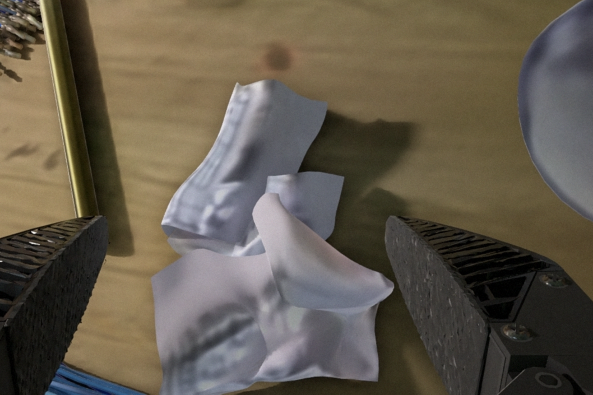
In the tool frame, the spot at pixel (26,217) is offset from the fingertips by 8.7 centimeters left, 1.9 centimeters down and 3.6 centimeters forward.
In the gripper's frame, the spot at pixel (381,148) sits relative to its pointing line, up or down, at 0.8 centimeters up.
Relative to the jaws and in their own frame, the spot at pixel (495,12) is 10.2 centimeters right, 5.7 centimeters up and 7.3 centimeters forward.
